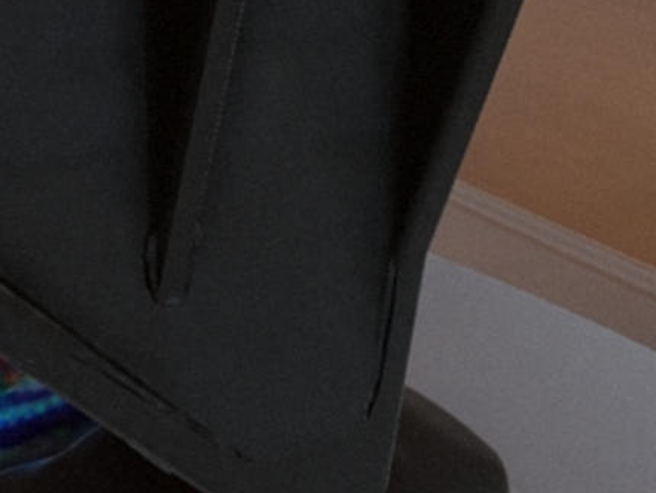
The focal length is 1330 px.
Q: Looking at this photo, what's the depth of the surface at 77,164?
A: The camera is 90 millimetres from the surface at 77,164.
Q: How far are the surface at 577,128 and the surface at 247,127 from each other?
A: I'd say 1477 millimetres.
Q: Ranking the surface at 577,128 and the surface at 340,273 by distance from the camera, which comes out farther?
A: The surface at 577,128 is farther.
Q: Of the surface at 247,127 and the surface at 543,208, which has the smaller depth?
A: The closer one is the surface at 247,127.
Q: What is the direct line distance between the surface at 165,313 and the surface at 77,164?
A: 15 millimetres
Q: Depth reading at the surface at 165,313?
A: Roughly 100 millimetres from the viewpoint.
Q: Estimate the distance between the camera and the surface at 55,321.
A: 93 millimetres.
